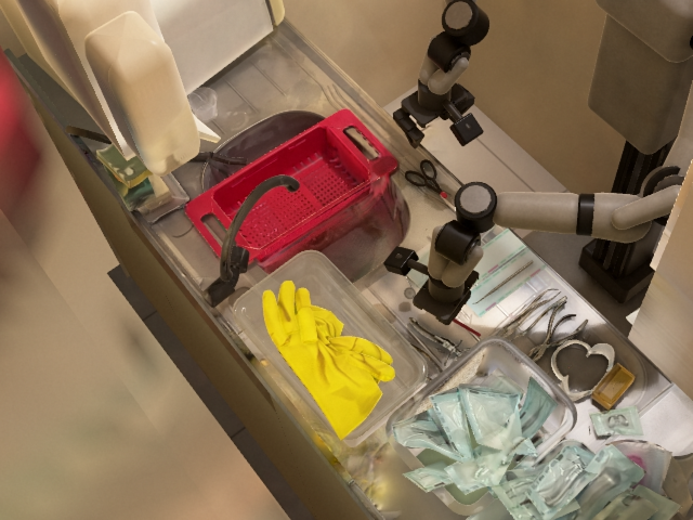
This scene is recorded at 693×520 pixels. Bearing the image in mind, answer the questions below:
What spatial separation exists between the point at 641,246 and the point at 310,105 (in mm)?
897

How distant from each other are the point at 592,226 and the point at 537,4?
119.8cm

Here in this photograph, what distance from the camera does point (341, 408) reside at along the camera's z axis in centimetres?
146.8

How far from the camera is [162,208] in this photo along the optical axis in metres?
1.84

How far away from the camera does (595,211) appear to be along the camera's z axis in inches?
56.07

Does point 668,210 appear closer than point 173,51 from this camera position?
Yes

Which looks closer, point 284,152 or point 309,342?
point 309,342

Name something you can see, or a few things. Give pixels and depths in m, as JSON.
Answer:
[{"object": "yellow rubber gloves", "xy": [332, 364], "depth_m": 1.490}, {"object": "black tap", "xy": [217, 294], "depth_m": 1.630}, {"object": "flat paper pouch", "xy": [500, 275], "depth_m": 1.717}]

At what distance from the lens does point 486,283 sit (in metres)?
1.71

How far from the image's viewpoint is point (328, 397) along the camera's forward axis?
4.832 ft

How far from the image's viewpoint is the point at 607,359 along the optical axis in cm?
162.3

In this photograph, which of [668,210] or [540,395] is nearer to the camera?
[668,210]

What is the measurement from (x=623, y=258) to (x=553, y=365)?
794mm

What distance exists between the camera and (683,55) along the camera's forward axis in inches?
60.02

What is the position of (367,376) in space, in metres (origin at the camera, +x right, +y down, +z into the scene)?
(0.032, 0.175, 1.485)

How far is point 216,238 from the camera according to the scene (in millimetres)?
1799

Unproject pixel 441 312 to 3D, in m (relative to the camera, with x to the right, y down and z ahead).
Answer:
(0.149, 0.083, 1.555)

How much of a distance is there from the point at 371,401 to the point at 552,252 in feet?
4.02
